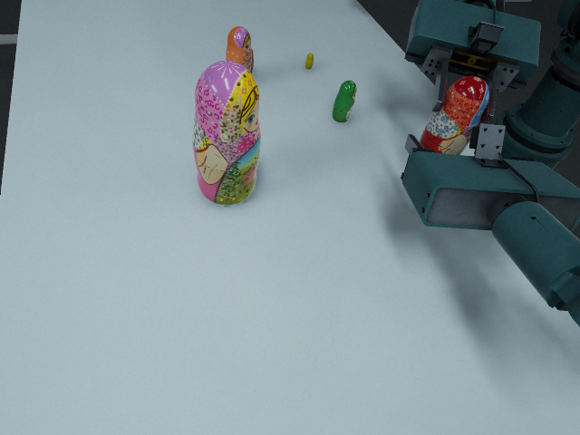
* **nearer of the orange doll located at (243, 48) and the large pink doll located at (222, 133):** The large pink doll.
* **the point at (214, 126) camera distance:** 39.8 centimetres.
* **the green doll located at (345, 95) z-depth:** 59.2 centimetres.
* **depth at the point at (370, 58):** 77.4 centimetres.
* **the point at (287, 363) depth from viewpoint:** 38.3 centimetres.
* **est. distance the orange doll located at (243, 48) to the green doll located at (345, 95):** 17.2 centimetres.
* **depth at the point at (181, 331):** 38.9 centimetres.
